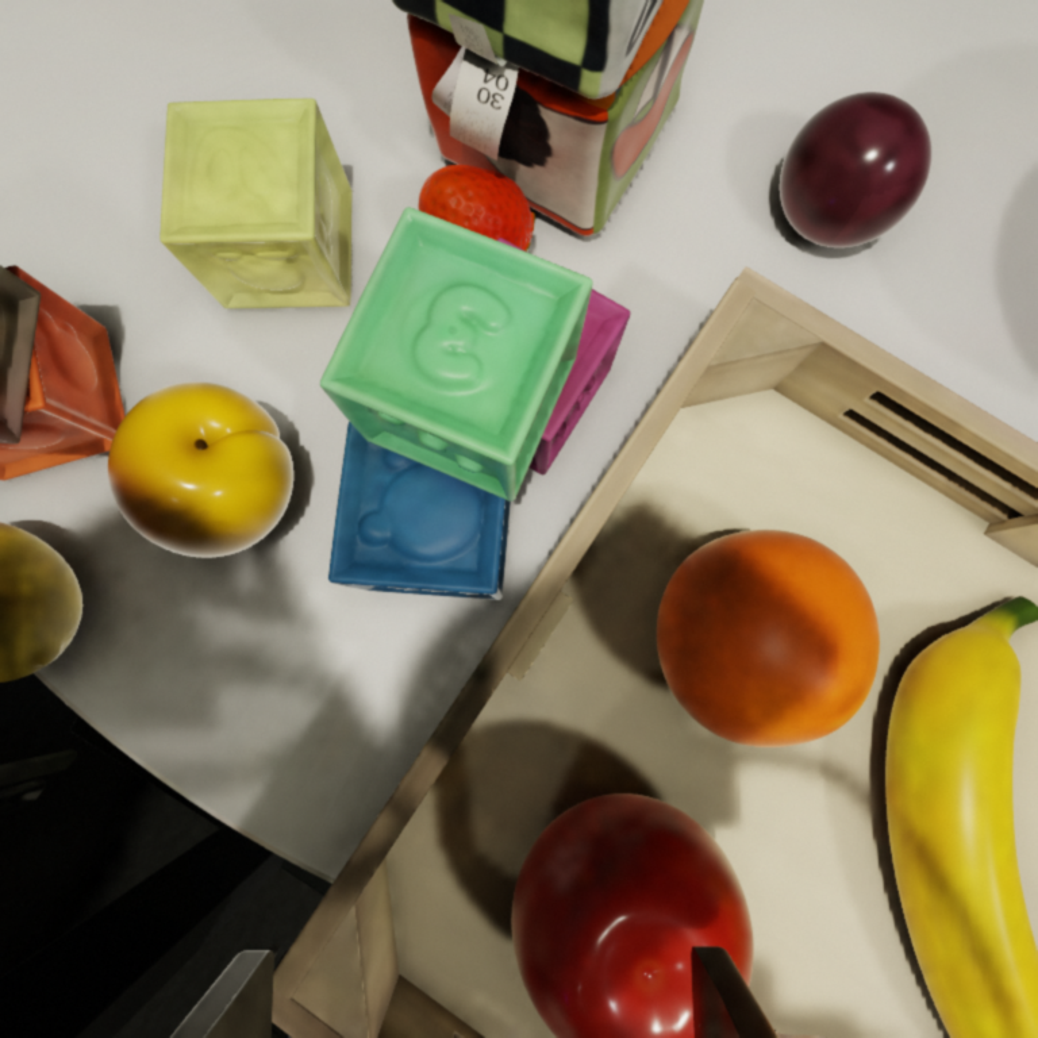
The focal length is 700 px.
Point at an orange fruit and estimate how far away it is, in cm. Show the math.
Pixel: (771, 654)
Edges: (656, 638), (879, 638)
Size in the image = 879 - 656 = 223 px
Real size: about 6.7 cm
Depth = focal length * real size / size in the image = 700 * 6.7 / 223 = 21.0 cm
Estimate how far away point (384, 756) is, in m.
0.27
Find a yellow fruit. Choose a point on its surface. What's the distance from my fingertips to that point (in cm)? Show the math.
Where the fingertips would meet: at (486, 970), depth: about 15.4 cm
Yellow fruit: at (212, 493), depth: about 22.7 cm
Forward = object depth - fingertip depth = 22.7 - 15.4 = 7.3 cm
Right of the fingertips: about -9.2 cm
Down from the fingertips: about -10.8 cm
Total distance = sqrt(forward^2 + right^2 + down^2) = sqrt(7.3^2 + (-9.2)^2 + (-10.8)^2) = 16.0 cm
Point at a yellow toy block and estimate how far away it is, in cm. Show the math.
Pixel: (239, 218)
Edges: (256, 100), (256, 307)
Size in the image = 307 - 100 = 207 px
Real size: about 7.6 cm
Depth = focal length * real size / size in the image = 700 * 7.6 / 207 = 25.7 cm
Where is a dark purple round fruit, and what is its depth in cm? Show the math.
Pixel: (877, 146)
Edges: (807, 121), (904, 218)
Size in the image = sqrt((904 - 807)^2 + (218 - 121)^2) = 137 px
Real size: about 5.2 cm
Depth = focal length * real size / size in the image = 700 * 5.2 / 137 = 26.6 cm
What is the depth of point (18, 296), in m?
0.23
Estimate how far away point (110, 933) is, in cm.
50.0
